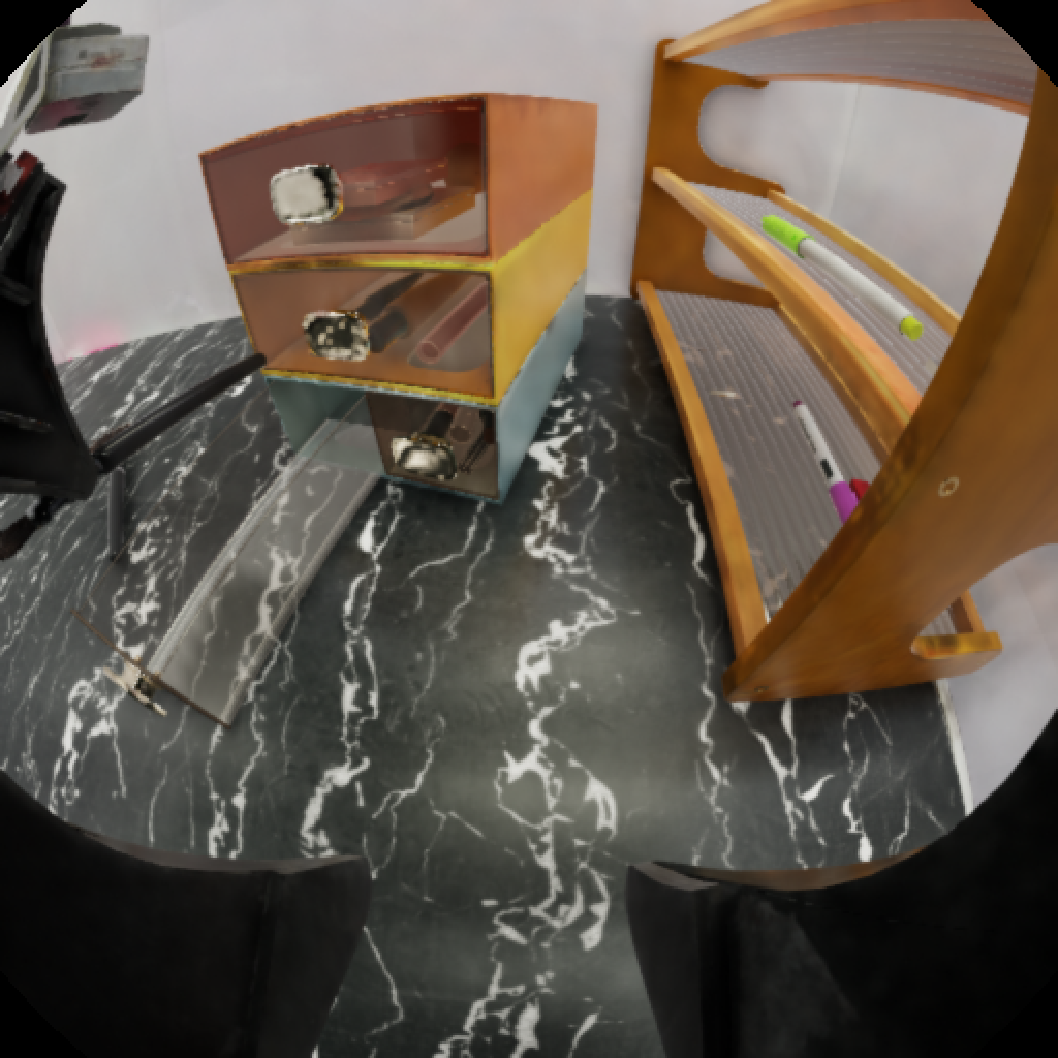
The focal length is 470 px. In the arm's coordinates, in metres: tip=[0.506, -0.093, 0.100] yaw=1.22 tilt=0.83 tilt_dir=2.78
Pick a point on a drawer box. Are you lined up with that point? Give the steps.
Drawer box: pixel (358, 323)
Where the gripper would land if lowered straight down: (514, 854)
Offset right in the picture ≈ -0.076 m
Offset up in the picture ≈ 0.199 m
Picture right, in the arm's axes = (cos(yaw), sin(yaw)) = (cos(1.22), sin(1.22)) = (0.344, 0.939)
Picture up, in the arm's axes = (-sin(yaw), cos(yaw)) = (-0.939, 0.344)
Move = offset right × picture right + offset up × picture up = -0.076 × (0.344, 0.939) + 0.199 × (-0.939, 0.344) = (-0.213, -0.003) m
Goal = tip + move = (0.506, -0.093) + (-0.213, -0.003) = (0.293, -0.096) m
Length of the move = √((-0.213)² + (-0.003)²) = 0.213 m
Lined up (within 0.02 m)? 0.213 ≥ 0.02, so no
